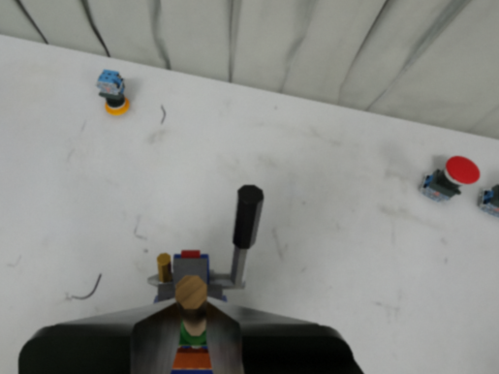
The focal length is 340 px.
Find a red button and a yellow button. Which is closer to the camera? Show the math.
Red button: at (452, 177), depth ~ 45.4 cm
Yellow button: at (112, 86), depth ~ 52.7 cm
Comparison: 45.4 < 52.7
Closer: red button
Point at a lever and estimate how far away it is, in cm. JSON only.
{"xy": [244, 242], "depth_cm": 26.7}
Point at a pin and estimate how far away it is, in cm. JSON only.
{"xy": [163, 258], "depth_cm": 30.1}
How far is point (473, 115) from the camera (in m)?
0.562
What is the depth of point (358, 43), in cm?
50.9
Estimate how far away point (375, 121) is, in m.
0.588
